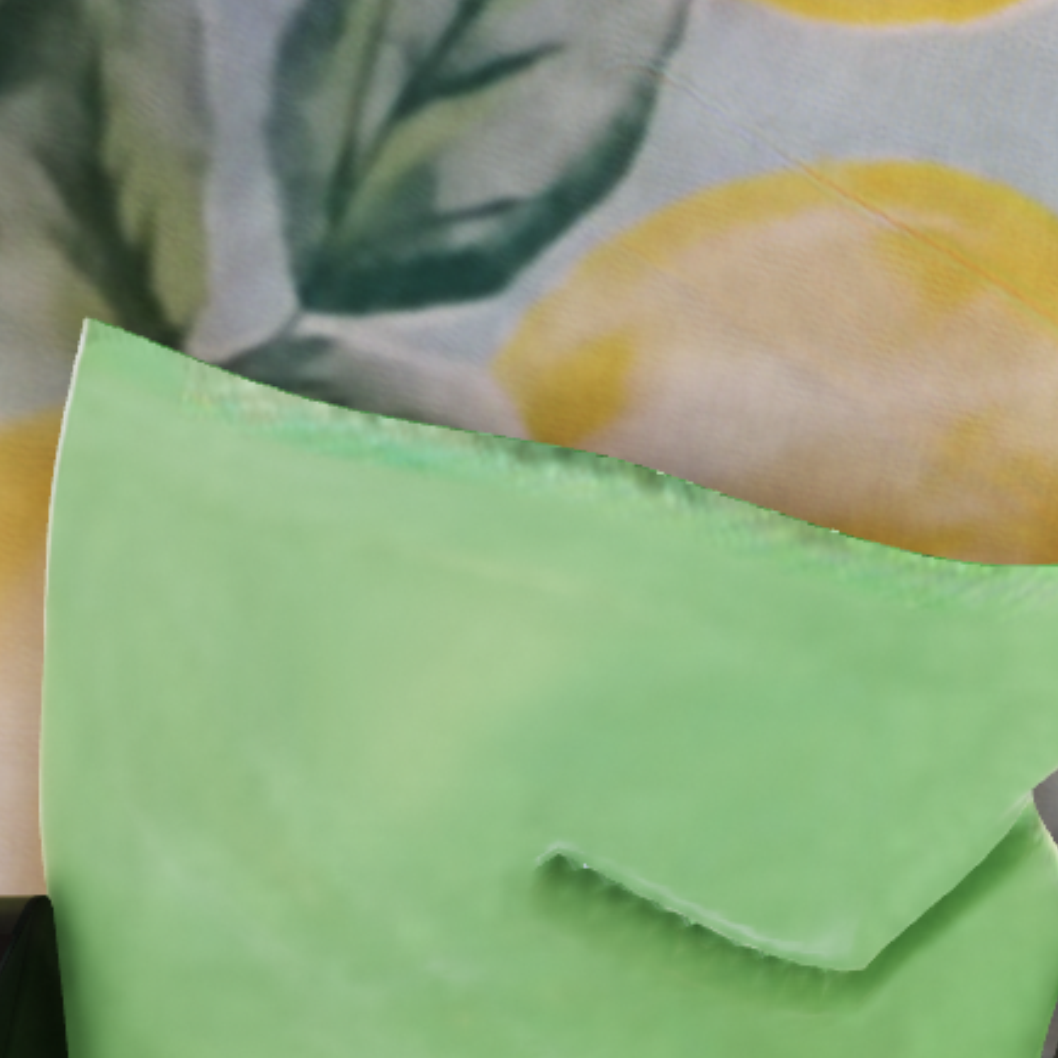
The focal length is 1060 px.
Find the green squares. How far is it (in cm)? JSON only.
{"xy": [553, 850], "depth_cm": 7.1}
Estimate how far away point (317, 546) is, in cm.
7.4
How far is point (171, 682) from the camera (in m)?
0.075
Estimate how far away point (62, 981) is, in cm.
8.1
